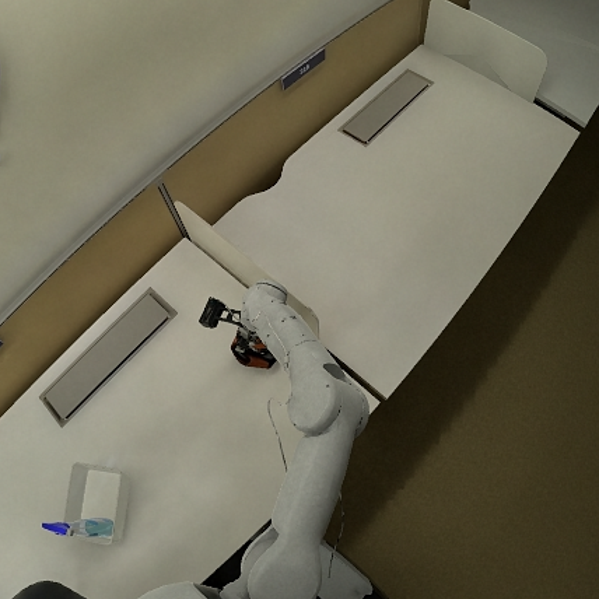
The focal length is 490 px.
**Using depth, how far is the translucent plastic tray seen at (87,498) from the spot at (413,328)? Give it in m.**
Roughly 1.07 meters in a straight line.

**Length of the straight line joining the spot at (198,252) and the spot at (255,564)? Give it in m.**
Looks like 1.05 meters.

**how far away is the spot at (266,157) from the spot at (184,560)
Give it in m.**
I get 1.32 meters.

